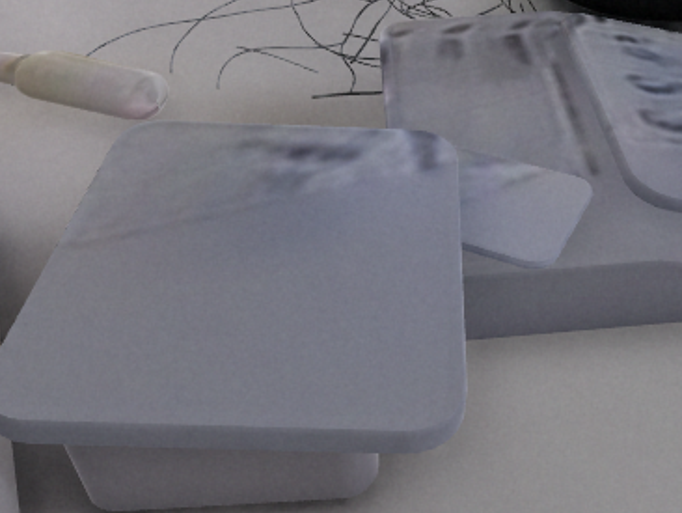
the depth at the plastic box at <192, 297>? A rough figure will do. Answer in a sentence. The range from the camera to the plastic box at <192, 297> is 14 centimetres.
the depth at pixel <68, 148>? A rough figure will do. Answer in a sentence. In this image, the depth of pixel <68, 148> is roughly 24 centimetres.
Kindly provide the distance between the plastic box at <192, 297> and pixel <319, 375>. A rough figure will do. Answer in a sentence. In the real scene, the plastic box at <192, 297> and pixel <319, 375> are separated by 3 centimetres, point to point.
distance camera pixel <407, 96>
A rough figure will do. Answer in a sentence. Seen from the camera, pixel <407, 96> lies at a depth of 21 centimetres.
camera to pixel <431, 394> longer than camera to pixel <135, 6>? No
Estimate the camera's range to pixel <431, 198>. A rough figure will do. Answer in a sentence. Along the camera's viewing axis, pixel <431, 198> is 16 centimetres out.
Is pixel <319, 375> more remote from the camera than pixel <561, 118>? No
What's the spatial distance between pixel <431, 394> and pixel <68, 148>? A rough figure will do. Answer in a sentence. In the real scene, pixel <431, 394> and pixel <68, 148> are separated by 15 centimetres, point to point.
